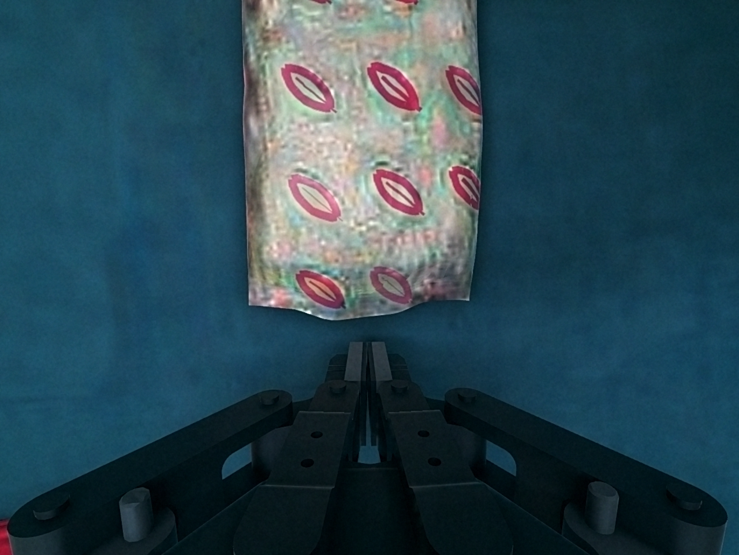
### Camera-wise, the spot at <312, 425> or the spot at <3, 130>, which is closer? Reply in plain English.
Closer: the spot at <312, 425>

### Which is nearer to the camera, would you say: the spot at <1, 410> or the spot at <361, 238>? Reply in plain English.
Going with the spot at <361, 238>.

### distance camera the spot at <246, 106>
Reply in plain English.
The camera is 5.8 in from the spot at <246, 106>.

